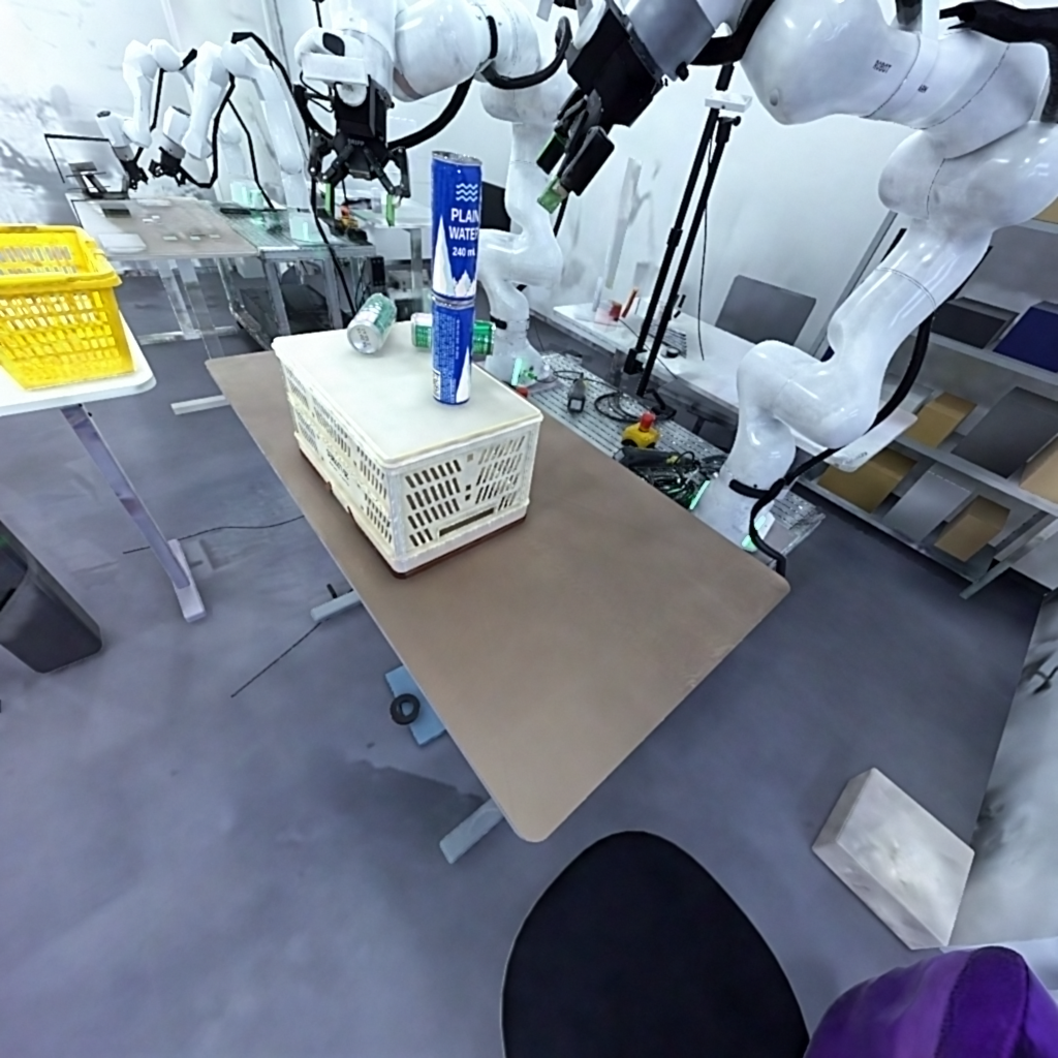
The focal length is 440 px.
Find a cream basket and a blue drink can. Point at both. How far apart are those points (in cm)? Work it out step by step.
Cream basket: at (405, 414), depth ≈ 57.8 cm
Blue drink can: at (456, 236), depth ≈ 47.1 cm
Offset across the image ≈ 18.5 cm
Depth offset = 57.8 - 47.1 = 10.7 cm
Distance = √(offset across the image² + depth offset²) = √(18.5² + 10.7²) = 21.4 cm
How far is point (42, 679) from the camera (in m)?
1.295
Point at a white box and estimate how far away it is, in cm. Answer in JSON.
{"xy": [894, 875], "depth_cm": 112.2}
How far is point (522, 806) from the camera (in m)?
0.455
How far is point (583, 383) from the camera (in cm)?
141.3
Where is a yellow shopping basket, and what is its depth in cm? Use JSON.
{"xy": [91, 349], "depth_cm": 84.2}
